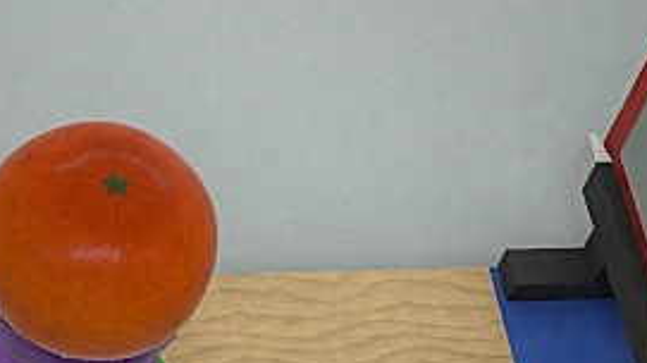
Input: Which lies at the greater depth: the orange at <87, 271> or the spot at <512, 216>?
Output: spot at <512, 216>
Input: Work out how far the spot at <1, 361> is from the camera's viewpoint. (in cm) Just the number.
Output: 69.0
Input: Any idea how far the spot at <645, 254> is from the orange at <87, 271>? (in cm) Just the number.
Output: 23.4
